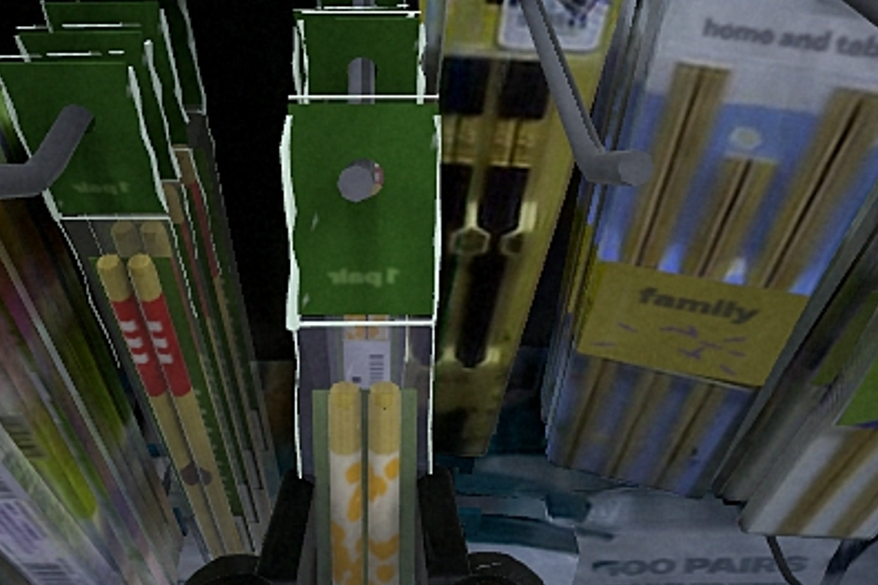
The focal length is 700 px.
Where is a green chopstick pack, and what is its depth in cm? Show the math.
Pixel: (364, 450)
Edge pixels: (297, 368), (431, 368)
Size in the image = 431 − 297 = 134 px
Physical size ≈ 2.4 cm
Distance = focal length × physical size ÷ size in the image = 700 × 2.4 ÷ 134 = 12.5 cm
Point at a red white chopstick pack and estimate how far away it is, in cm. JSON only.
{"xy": [213, 497], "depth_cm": 22.9}
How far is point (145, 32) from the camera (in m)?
0.151
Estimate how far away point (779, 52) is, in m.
0.202
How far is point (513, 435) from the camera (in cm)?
45.8
